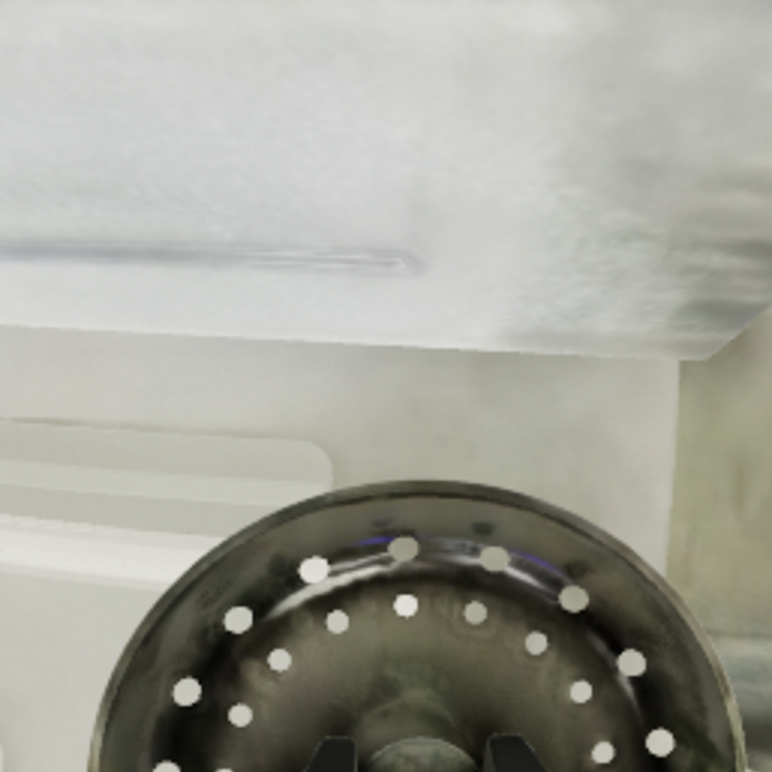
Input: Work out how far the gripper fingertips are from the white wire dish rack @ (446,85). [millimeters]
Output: 79 mm.
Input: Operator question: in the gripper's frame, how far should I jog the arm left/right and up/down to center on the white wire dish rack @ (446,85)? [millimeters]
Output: 3 mm to the right and 77 mm up.
